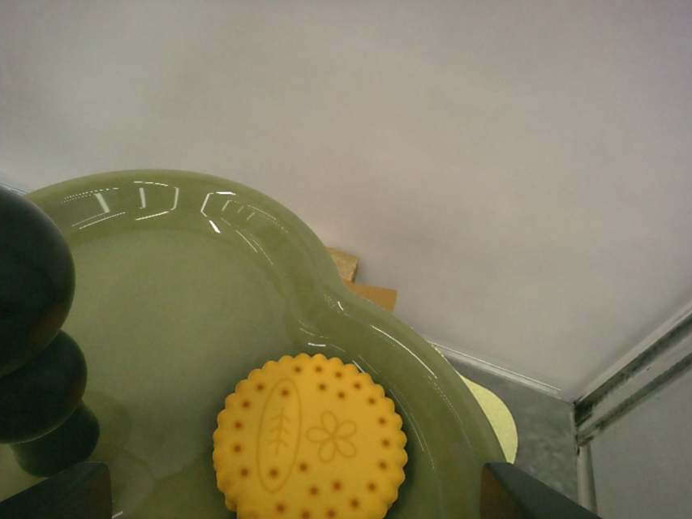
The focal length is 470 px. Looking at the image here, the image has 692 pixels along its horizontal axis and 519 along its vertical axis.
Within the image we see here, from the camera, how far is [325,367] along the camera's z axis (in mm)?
130

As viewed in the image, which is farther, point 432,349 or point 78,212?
point 78,212

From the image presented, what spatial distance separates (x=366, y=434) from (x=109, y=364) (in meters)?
0.07

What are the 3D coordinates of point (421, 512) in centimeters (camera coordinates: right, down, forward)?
(1.8, 6.2, 11.7)

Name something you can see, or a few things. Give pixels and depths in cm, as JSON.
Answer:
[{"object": "round scalloped cookie", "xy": [323, 456], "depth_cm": 11.3}]

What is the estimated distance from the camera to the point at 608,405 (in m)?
0.42

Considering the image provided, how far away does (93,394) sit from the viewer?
0.393 feet

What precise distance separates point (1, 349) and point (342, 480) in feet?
0.26

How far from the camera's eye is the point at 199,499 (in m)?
0.11

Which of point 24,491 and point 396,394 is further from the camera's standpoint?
point 396,394

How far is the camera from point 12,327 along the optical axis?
0.195ft

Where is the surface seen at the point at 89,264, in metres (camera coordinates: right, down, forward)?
(-0.085, 0.002, 0.154)

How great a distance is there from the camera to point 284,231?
163 mm

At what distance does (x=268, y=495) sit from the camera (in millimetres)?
105

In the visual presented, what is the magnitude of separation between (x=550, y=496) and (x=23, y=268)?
0.246ft

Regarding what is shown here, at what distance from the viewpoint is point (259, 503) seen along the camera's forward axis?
0.340ft

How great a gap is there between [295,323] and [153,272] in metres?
0.05

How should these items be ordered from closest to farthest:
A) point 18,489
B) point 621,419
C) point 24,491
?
point 24,491
point 18,489
point 621,419
